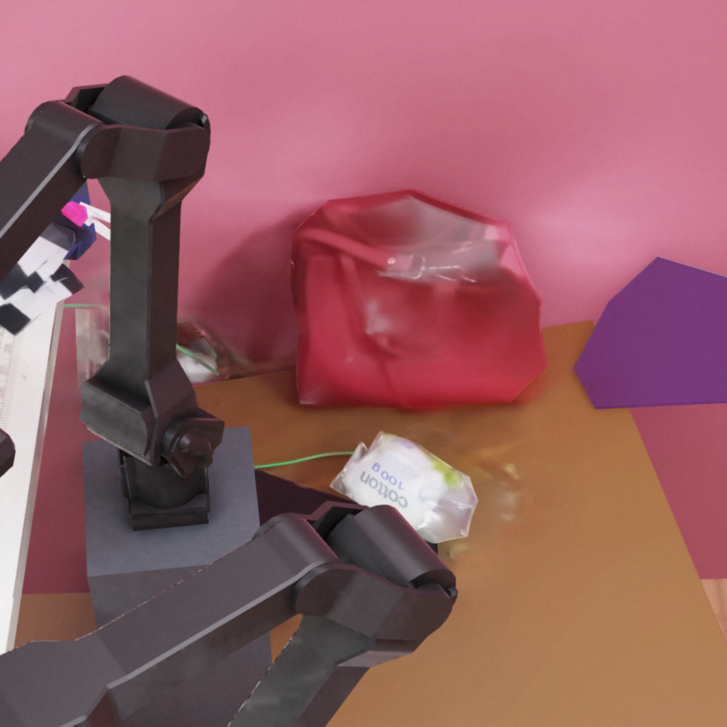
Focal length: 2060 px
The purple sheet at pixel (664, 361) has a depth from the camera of 2.08 m.
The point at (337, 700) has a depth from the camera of 1.26 m.
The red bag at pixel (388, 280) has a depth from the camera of 1.97 m.
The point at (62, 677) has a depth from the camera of 1.11 m.
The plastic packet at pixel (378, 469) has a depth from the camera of 1.94 m.
